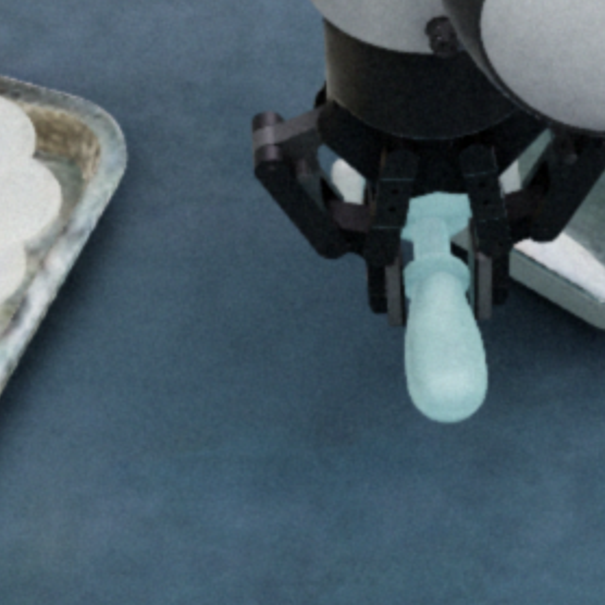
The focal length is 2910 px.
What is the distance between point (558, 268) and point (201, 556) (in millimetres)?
191

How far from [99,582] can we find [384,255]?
0.169 m

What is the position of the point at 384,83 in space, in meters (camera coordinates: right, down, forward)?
(0.027, -0.073, 0.978)

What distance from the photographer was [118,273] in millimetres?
1211

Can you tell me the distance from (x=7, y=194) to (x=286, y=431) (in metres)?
0.163

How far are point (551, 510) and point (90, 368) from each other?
7.76 inches

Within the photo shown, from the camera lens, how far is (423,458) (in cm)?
114.3

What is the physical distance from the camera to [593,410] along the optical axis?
115.5 cm

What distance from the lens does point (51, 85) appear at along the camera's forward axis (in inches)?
50.49

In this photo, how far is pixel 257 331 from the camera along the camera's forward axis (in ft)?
3.896

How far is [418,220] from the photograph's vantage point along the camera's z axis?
112.4 centimetres

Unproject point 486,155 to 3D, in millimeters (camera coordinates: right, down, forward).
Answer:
(65, -52, 1025)

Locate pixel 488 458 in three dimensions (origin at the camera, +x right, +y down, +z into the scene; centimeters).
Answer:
(7.3, 6.1, 114.2)

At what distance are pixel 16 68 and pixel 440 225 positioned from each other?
0.844 feet

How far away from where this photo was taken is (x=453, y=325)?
1.080 meters

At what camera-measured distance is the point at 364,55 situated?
0.973 metres

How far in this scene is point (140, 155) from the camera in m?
1.253
